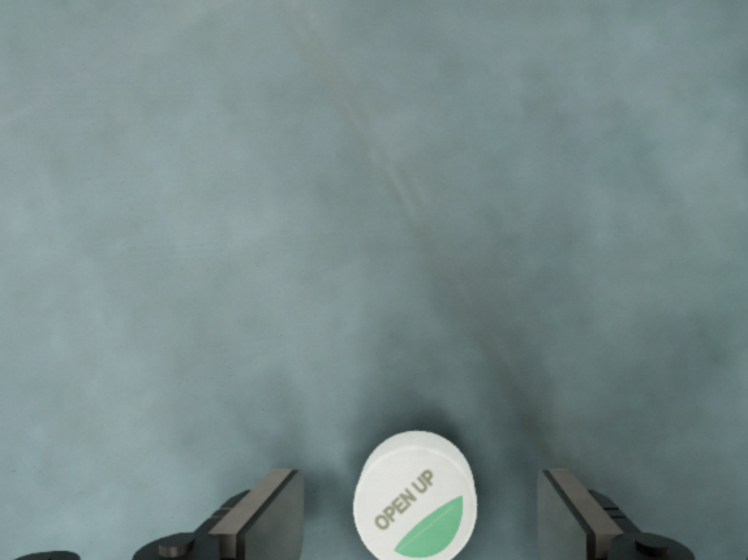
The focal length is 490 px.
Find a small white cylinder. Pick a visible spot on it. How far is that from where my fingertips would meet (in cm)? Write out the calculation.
Where the fingertips would meet: at (420, 514), depth ≈ 11.8 cm
Small white cylinder: at (403, 474), depth ≈ 12.0 cm
Ahead = object depth - fingertip depth = 12.0 - 11.8 = 0.2 cm
Right of the fingertips ≈ -0.4 cm
Down from the fingertips ≈ -0.9 cm
Distance = sqrt(ahead^2 + right^2 + down^2) = sqrt(0.2^2 + (-0.4)^2 + (-0.9)^2) = 1.0 cm
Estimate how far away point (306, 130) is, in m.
0.139
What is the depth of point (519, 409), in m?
0.135
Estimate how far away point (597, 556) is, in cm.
8.4
